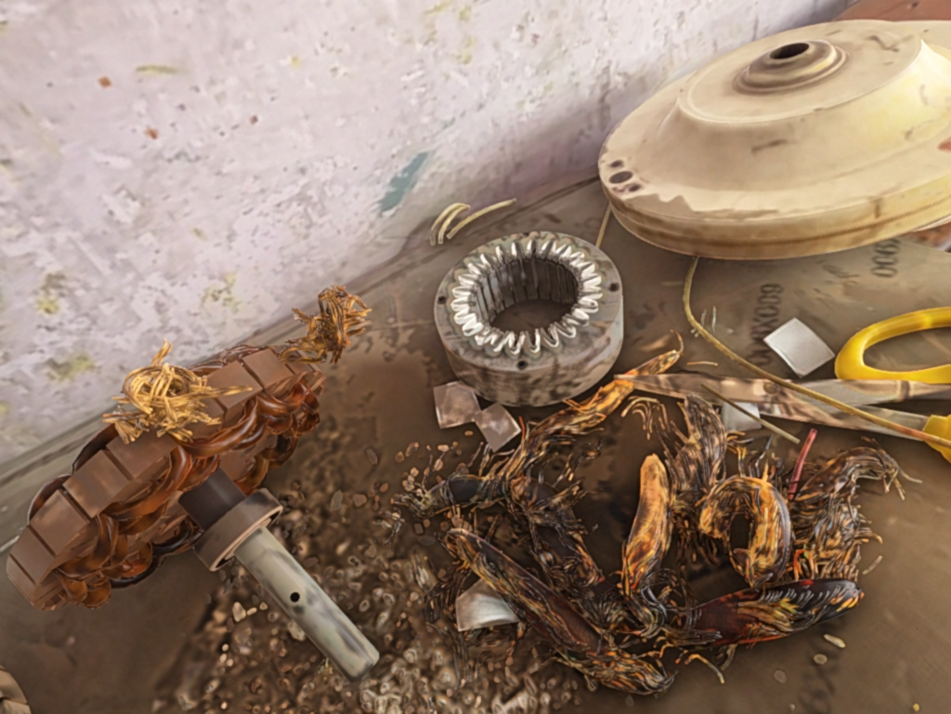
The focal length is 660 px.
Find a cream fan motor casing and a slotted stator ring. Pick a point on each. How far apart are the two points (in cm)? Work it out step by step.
Cream fan motor casing: at (808, 181), depth ≈ 28.3 cm
Slotted stator ring: at (569, 354), depth ≈ 29.6 cm
Offset across the image ≈ 12.6 cm
Depth offset = 29.6 - 28.3 = 1.3 cm
Distance = sqrt(offset across the image^2 + depth offset^2) = sqrt(12.6^2 + 1.3^2) = 12.7 cm
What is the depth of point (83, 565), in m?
0.208
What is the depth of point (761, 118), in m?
0.301
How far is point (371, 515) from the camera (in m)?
0.301
